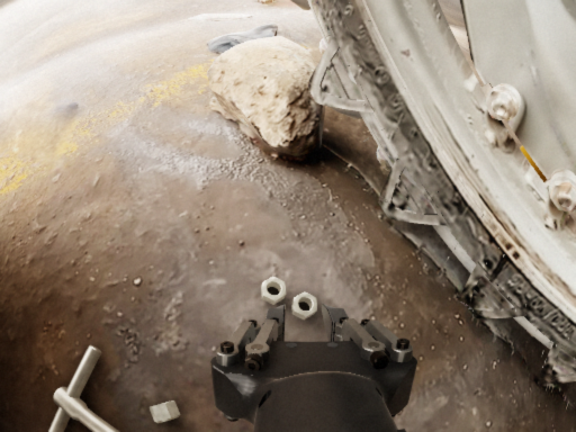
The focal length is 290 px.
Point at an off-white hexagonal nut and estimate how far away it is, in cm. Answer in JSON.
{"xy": [314, 307], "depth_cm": 23.2}
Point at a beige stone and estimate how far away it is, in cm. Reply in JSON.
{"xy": [279, 66], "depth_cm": 31.1}
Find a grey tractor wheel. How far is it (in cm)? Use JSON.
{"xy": [383, 95], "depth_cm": 22.5}
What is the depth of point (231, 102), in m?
0.33
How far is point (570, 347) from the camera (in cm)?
16.0
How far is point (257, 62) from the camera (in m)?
0.31
